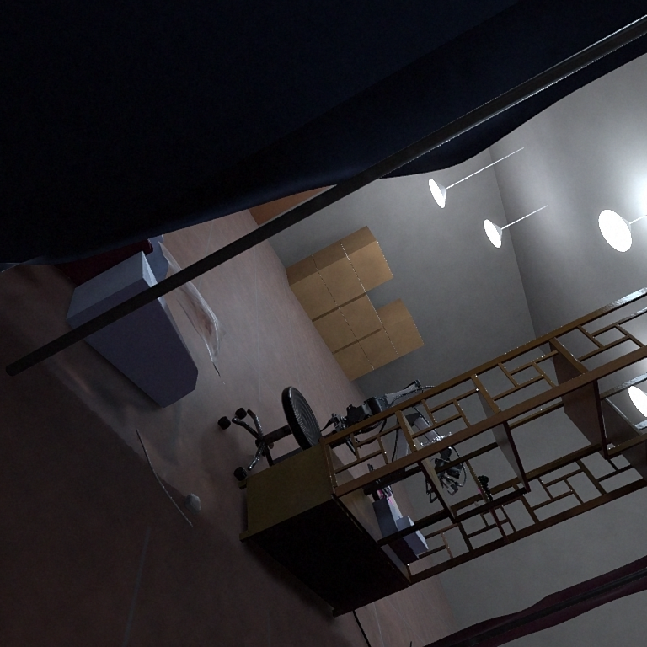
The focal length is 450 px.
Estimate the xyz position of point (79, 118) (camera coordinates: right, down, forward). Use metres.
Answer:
(-0.471, -0.396, 0.876)

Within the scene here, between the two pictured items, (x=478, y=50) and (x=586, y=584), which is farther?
(x=586, y=584)

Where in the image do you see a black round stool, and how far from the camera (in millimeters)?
(296, 420), 1762 millimeters

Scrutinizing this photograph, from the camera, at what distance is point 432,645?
2161mm

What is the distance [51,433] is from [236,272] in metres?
2.348

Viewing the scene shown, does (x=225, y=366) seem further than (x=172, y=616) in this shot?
Yes

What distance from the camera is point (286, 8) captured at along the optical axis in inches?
32.51

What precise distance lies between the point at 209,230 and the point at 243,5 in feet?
7.980

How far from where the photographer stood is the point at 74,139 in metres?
0.897

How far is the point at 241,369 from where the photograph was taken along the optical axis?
7.929 feet

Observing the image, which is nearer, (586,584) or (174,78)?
(174,78)

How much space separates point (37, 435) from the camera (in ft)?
3.262

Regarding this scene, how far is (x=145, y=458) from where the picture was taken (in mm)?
1304

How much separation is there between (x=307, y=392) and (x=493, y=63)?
288.6cm

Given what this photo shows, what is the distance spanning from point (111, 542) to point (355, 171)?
1.019 meters

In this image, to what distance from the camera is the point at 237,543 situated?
1.553m

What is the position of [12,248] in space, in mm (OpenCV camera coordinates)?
(-691, -167, 1007)

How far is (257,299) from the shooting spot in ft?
11.511
